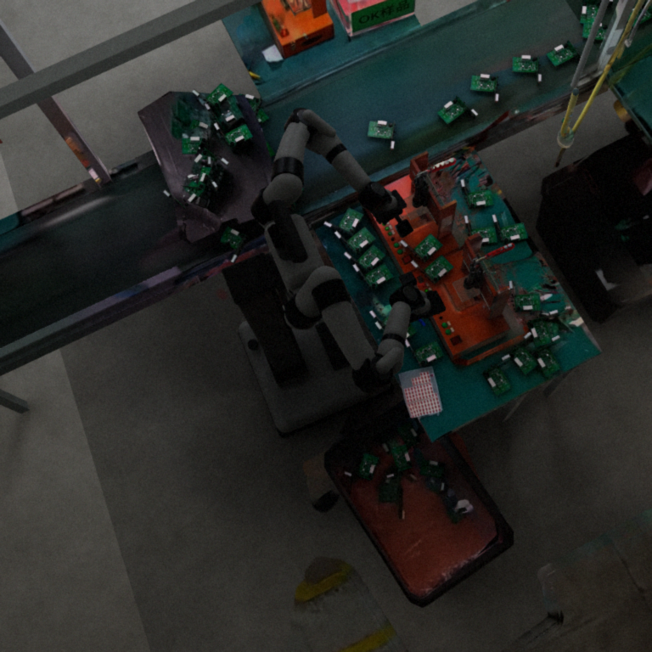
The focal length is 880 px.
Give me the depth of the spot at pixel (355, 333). 2.21 m.
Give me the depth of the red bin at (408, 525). 3.17 m.
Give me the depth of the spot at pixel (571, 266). 3.42 m.
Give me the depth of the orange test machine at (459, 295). 2.67 m.
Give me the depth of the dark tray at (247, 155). 2.93 m.
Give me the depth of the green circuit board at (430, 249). 2.82 m.
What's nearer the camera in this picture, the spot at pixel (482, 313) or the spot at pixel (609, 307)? The spot at pixel (482, 313).
